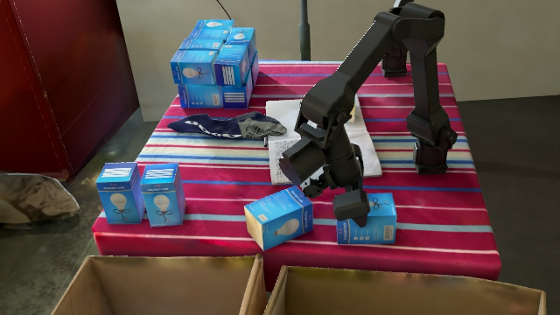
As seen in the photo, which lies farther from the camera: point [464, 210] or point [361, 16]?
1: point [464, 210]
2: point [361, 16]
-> 2
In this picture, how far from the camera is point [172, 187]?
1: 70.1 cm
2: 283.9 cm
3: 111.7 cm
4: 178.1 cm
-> 3
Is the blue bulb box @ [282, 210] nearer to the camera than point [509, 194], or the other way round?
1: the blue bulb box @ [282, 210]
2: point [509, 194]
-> 1
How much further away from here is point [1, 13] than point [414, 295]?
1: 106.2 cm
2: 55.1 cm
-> 1
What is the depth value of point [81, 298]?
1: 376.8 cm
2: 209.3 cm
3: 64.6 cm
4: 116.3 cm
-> 4
